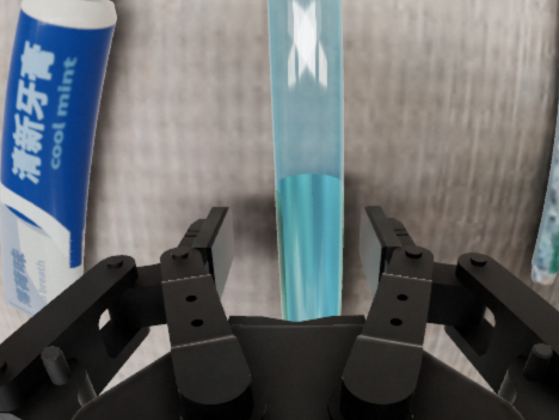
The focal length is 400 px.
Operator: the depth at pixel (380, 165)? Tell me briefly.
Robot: I'd say 16.1 cm.
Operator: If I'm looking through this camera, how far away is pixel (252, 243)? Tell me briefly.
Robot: Approximately 17.7 cm.
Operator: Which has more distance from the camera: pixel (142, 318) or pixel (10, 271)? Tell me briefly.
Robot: I think pixel (10, 271).
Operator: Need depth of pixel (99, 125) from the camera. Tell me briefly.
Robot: Close to 15.9 cm.
